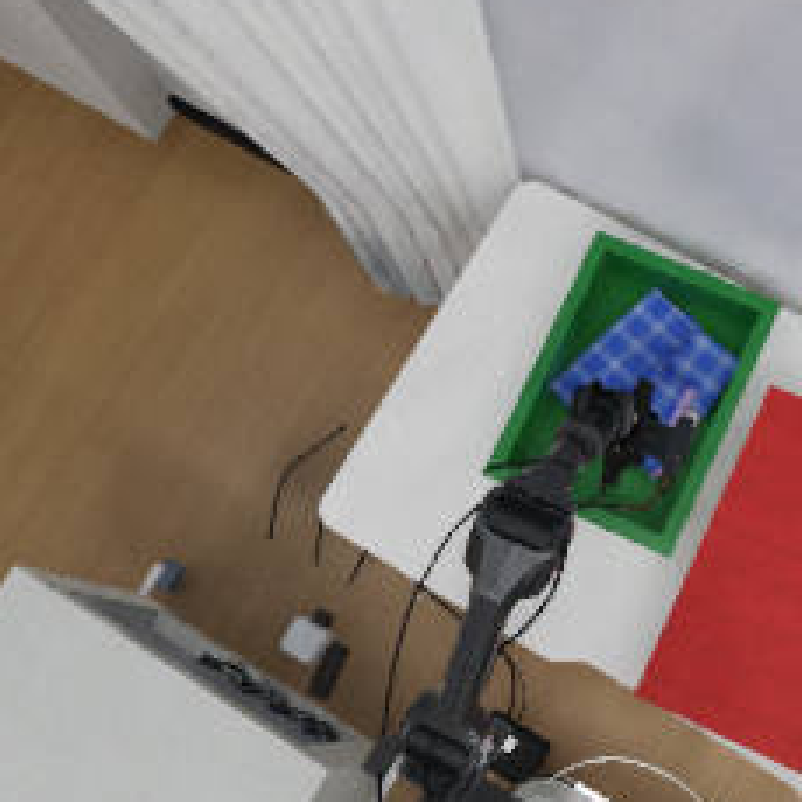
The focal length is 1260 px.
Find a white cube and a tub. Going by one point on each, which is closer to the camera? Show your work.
White cube: at (299, 642), depth ≈ 242.9 cm
Tub: at (740, 330), depth ≈ 179.0 cm
Comparison: 179.0 < 242.9
Closer to the camera: tub
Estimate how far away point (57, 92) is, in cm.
285.7
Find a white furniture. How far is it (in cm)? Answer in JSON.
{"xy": [68, 684], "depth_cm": 191.4}
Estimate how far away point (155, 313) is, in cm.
271.1
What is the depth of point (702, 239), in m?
1.784
